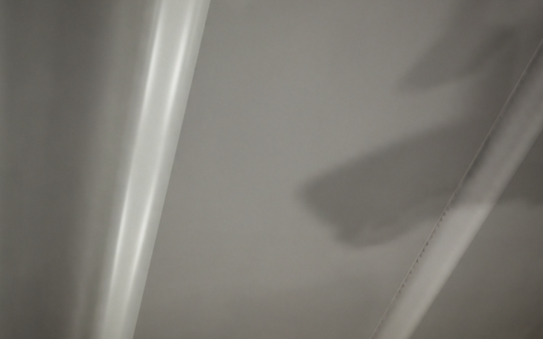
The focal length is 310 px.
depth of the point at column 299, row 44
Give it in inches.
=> 4.6
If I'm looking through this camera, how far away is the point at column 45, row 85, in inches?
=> 3.8
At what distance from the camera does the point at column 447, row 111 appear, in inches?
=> 6.4
